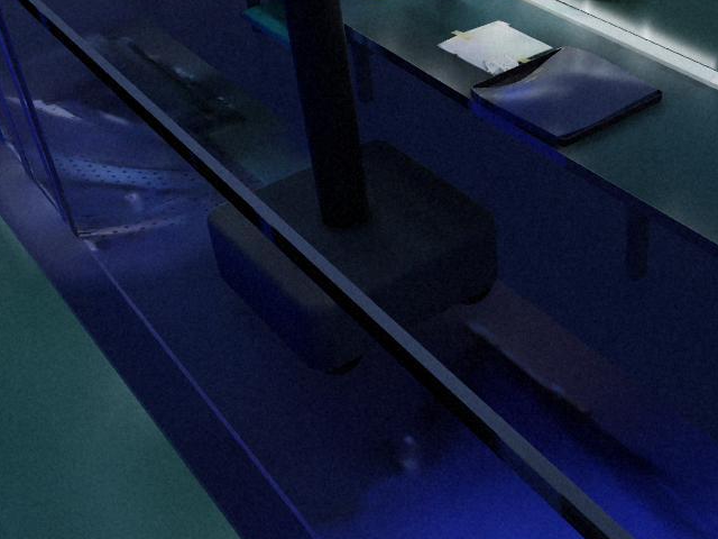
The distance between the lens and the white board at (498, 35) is 259 cm.
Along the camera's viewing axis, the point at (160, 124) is 196 cm out.
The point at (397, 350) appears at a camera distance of 141 cm.
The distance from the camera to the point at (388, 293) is 259 cm.
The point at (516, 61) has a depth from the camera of 247 cm.
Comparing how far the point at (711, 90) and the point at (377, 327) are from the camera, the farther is the point at (711, 90).
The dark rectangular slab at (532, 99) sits 225 cm from the camera.
